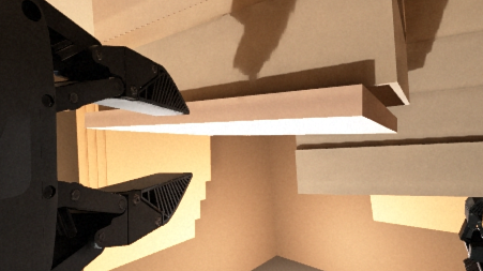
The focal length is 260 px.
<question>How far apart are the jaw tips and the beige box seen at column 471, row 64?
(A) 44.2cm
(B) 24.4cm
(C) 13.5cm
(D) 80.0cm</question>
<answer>A</answer>
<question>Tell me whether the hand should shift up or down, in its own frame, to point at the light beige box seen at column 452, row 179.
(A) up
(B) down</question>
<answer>B</answer>
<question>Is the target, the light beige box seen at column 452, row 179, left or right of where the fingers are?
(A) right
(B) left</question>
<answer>A</answer>
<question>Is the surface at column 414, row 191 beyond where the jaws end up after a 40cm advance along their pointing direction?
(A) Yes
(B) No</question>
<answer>B</answer>
